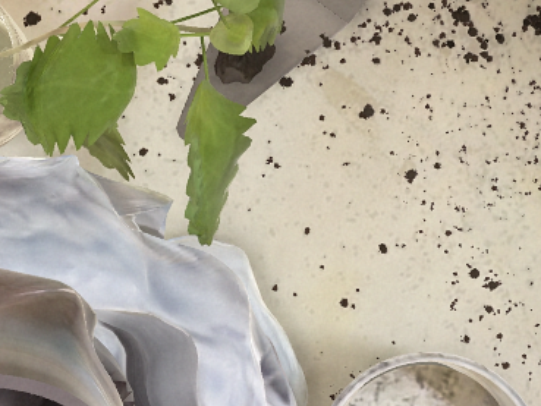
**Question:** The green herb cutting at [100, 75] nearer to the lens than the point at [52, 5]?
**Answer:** yes

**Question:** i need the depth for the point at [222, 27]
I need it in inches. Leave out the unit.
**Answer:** 21.9

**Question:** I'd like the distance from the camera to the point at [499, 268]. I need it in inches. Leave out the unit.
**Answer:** 29.1

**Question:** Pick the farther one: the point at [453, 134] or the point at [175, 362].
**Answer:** point at [453, 134]

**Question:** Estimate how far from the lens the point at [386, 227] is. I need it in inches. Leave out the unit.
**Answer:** 29.2

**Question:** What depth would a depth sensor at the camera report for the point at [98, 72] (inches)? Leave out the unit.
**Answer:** 21.8

